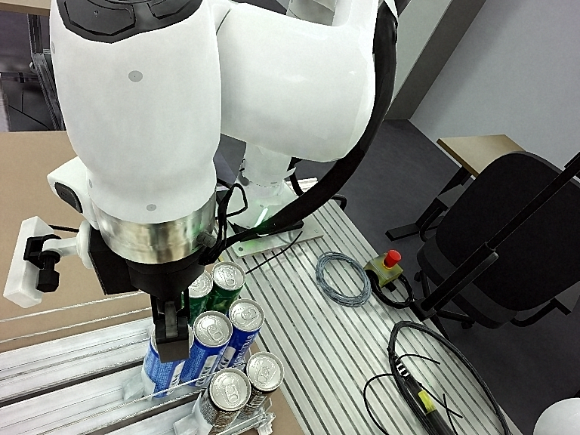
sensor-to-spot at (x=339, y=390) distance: 804 millimetres
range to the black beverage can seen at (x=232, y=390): 469 millimetres
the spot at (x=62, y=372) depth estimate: 521 millimetres
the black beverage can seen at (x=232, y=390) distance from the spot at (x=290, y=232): 627 millimetres
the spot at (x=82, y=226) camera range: 296 millimetres
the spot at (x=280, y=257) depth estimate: 1009 millimetres
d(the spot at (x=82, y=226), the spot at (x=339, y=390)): 676 millimetres
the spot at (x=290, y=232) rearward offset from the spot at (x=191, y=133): 858 millimetres
